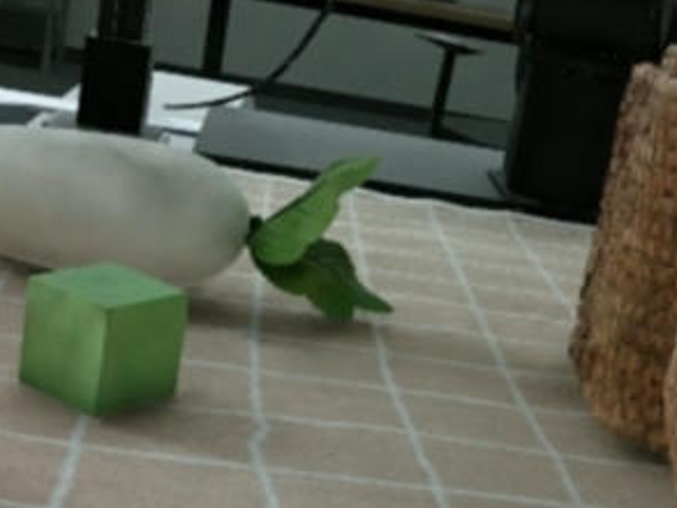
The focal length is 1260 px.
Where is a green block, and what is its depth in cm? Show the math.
Position in the image: (107, 361)
Edge pixels: (23, 332), (182, 348)
Span in the image = √((182 - 23)² + (348 - 332)²) = 160 px
Physical span ≈ 4.7 cm
Distance from the camera = focal length · physical span / span in the image = 1260 · 4.7 / 160 = 37.0 cm
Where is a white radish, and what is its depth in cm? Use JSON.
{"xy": [128, 222], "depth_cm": 45.8}
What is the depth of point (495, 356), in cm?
48.9
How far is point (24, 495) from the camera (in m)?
0.31
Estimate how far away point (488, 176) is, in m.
0.86
